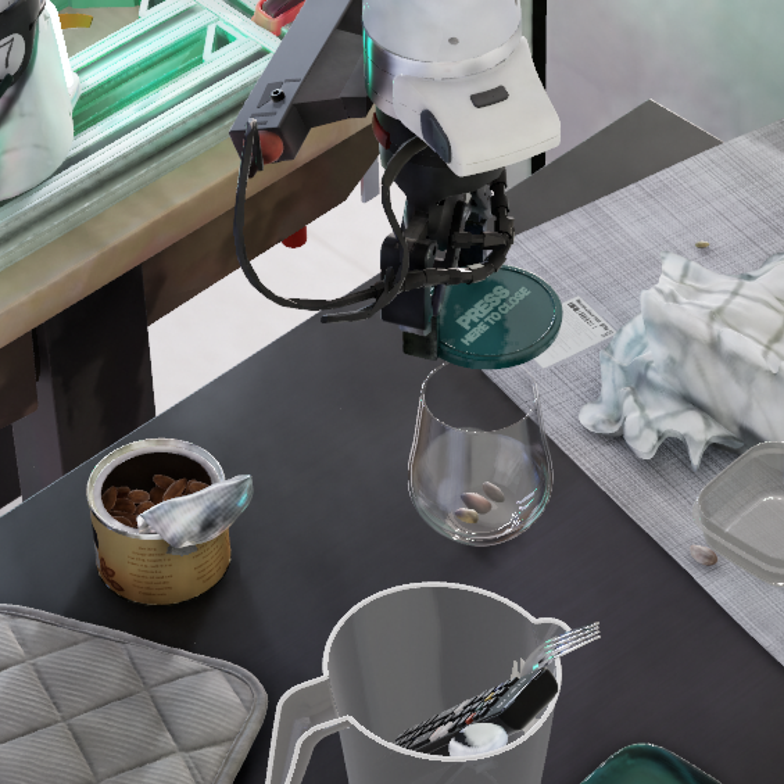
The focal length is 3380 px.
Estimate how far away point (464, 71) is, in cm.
183.9
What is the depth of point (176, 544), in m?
2.02
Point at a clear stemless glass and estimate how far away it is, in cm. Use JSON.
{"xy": [508, 484], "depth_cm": 205.1}
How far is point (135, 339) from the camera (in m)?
2.42
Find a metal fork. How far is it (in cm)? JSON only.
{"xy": [573, 634], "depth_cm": 187.5}
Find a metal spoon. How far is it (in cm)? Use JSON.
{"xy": [476, 734], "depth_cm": 181.3}
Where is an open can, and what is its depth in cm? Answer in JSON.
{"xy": [181, 534], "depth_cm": 202.1}
